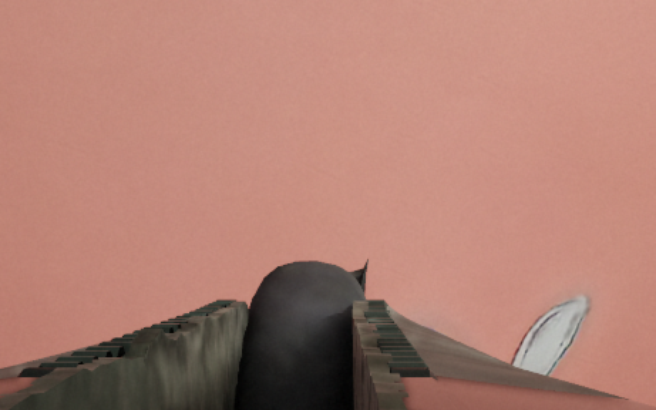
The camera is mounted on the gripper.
Question: What's the camera depth reading for the spot at (299, 382)? (in centimetres) Number only.
Answer: 7.4

Question: Quick one: depth of the spot at (254, 306)? (in centimetres) Number only.
Answer: 8.5

Question: Depth reading at the spot at (319, 358)? (in centimetres) Number only.
Answer: 7.6

Question: What's the range from the camera to the spot at (443, 350)? (in centimetres) Number only.
Answer: 5.4

Question: distance the spot at (319, 358) and the spot at (443, 350)
(in centimetres) Number only.
Answer: 2.4

Question: Find the depth of the spot at (291, 326). (in centimetres) Number only.
Answer: 7.9

